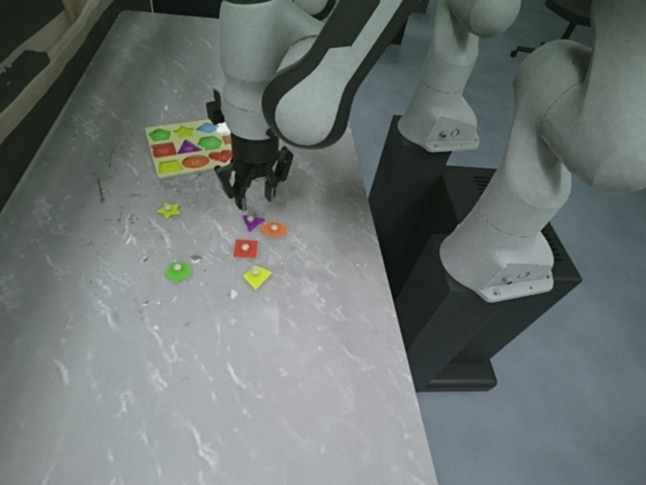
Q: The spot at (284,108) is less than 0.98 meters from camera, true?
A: Yes
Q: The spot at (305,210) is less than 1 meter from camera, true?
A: Yes
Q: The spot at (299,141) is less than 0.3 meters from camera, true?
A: No
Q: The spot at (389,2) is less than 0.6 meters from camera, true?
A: Yes
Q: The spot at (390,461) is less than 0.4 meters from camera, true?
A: No
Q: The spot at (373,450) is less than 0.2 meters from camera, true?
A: No
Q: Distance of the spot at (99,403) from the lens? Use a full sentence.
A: The spot at (99,403) has a depth from the camera of 0.505 meters.
